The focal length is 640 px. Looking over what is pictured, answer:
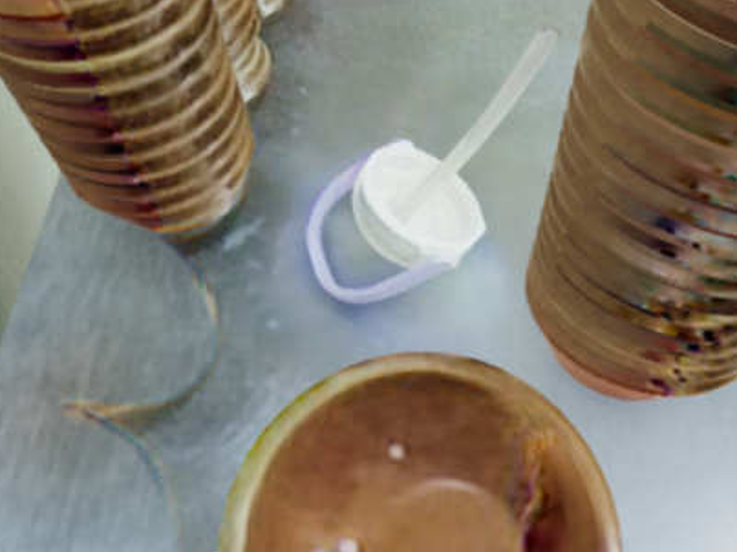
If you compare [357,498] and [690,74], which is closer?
[690,74]

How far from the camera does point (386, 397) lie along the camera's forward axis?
0.699 feet

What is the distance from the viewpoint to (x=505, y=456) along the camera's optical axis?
210 mm

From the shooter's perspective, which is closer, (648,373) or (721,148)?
(721,148)

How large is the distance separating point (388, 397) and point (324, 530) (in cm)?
4.7

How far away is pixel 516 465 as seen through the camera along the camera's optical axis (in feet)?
0.681

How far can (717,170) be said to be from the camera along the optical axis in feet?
0.613

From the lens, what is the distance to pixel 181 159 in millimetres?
364

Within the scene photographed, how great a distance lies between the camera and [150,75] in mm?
324

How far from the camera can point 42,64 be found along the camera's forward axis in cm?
30.7

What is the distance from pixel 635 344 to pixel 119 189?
0.291m

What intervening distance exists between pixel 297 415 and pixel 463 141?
0.660 ft

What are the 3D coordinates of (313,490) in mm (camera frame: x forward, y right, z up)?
(208, -17, -69)

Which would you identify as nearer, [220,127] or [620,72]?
[620,72]

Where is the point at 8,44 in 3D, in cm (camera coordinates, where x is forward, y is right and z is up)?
(31.1, -16.6, 10.7)

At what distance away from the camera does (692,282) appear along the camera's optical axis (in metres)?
0.228

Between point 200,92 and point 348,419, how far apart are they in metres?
0.218
